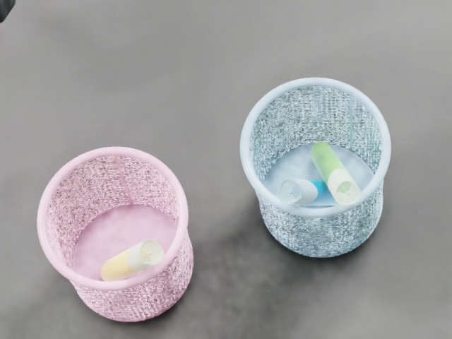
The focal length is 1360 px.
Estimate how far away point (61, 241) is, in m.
0.868
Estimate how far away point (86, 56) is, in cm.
95.9
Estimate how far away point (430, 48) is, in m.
0.944
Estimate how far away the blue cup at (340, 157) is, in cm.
81.6
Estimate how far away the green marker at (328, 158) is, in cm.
85.0
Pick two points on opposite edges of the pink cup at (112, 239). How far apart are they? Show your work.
Actual size ≈ 8.7 cm
Edge pixels: (68, 278), (179, 182)
Size in the image = √((179 − 68)² + (278 − 182)²) = 147 px
